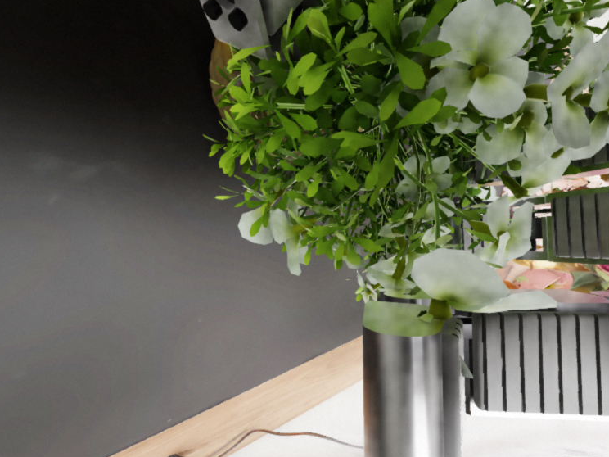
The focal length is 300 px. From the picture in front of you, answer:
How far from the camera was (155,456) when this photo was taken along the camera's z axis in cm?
29.6

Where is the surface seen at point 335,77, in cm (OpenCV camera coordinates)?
(0.6, -3.1, 6.3)

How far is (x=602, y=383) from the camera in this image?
0.061 m

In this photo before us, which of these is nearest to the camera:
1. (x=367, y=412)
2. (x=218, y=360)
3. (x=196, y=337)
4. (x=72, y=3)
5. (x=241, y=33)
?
(x=367, y=412)

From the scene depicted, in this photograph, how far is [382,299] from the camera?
8.1 centimetres

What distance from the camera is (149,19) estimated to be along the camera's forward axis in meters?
0.142

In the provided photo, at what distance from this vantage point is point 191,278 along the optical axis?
0.219 m

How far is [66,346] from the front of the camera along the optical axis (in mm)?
192

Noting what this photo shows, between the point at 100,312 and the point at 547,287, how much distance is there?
0.885 metres

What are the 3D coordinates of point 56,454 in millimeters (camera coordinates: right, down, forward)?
(-184, 168, 225)

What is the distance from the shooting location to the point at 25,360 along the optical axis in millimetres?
182

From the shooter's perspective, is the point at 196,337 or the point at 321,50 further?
the point at 196,337

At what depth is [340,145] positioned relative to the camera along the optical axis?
0.199 ft

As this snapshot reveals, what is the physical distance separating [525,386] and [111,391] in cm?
26.6

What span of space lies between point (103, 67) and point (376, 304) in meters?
0.160

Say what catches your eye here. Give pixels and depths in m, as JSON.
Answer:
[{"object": "green foliage ball", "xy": [457, 66], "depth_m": 0.058}]

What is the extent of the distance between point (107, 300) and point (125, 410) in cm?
11.3

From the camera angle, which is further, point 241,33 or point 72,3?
point 72,3
